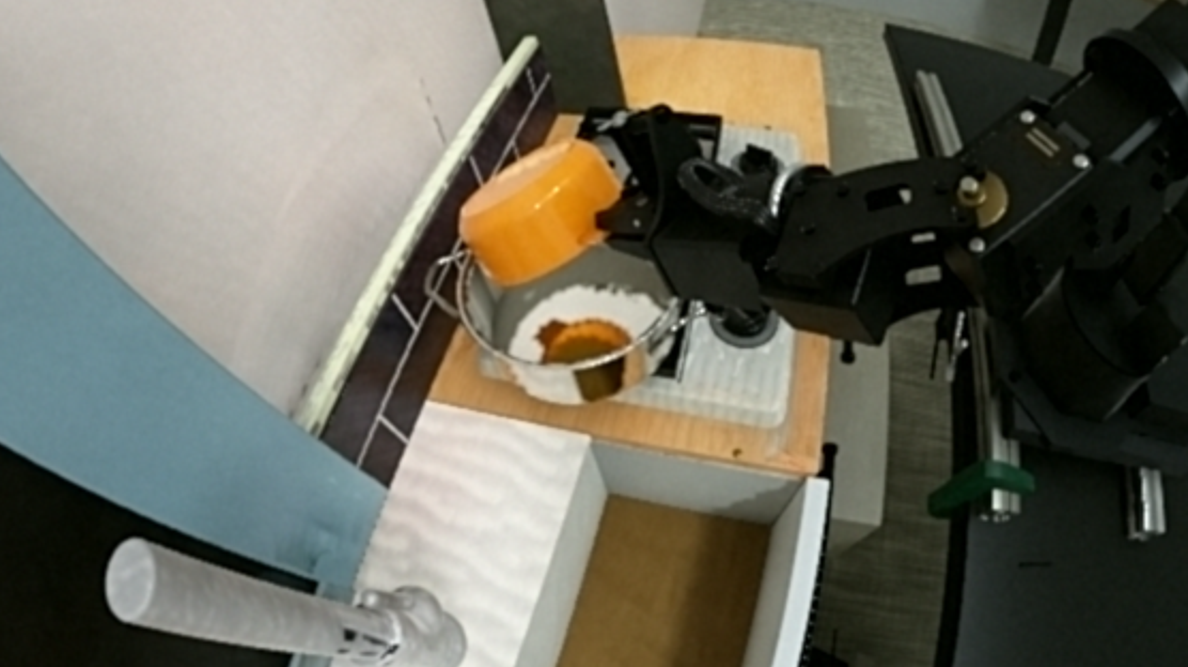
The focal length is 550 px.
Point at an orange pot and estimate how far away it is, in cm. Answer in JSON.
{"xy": [539, 212], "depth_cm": 25.3}
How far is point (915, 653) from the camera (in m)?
0.793
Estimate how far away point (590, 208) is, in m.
0.261
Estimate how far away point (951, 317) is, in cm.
38.9
